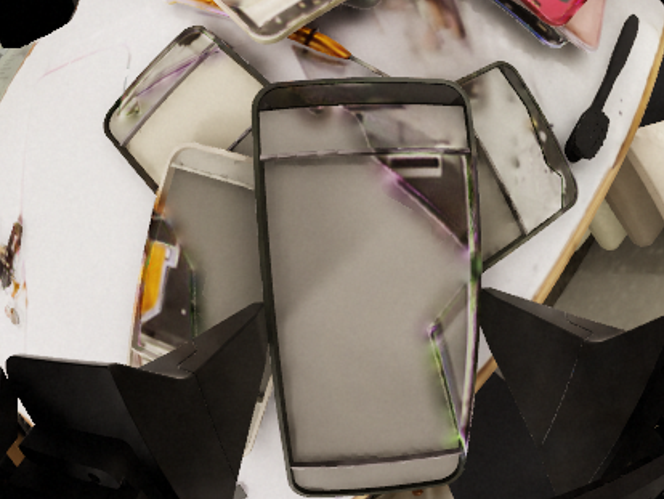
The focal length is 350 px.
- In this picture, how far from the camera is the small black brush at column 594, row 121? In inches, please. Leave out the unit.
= 4.8
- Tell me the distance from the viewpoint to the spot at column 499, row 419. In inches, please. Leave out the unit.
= 12.5
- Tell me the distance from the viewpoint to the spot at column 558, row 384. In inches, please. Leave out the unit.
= 2.6
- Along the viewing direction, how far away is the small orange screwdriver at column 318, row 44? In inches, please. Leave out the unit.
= 5.1
